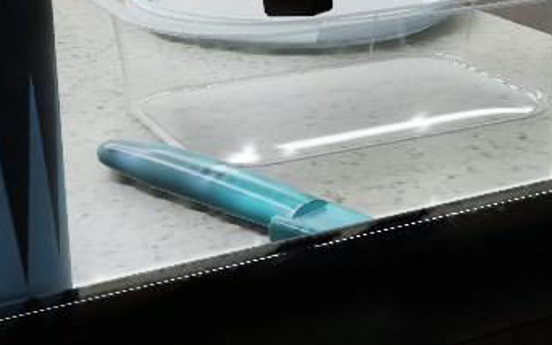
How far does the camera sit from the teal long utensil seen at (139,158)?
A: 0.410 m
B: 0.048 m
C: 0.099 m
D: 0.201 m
A: 0.410 m
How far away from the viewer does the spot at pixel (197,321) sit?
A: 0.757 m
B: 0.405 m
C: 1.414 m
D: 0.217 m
D: 0.217 m
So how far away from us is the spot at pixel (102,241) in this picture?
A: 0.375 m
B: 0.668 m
A: 0.375 m
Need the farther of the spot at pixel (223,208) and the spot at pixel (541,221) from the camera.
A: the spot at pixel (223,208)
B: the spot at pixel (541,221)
A: the spot at pixel (223,208)
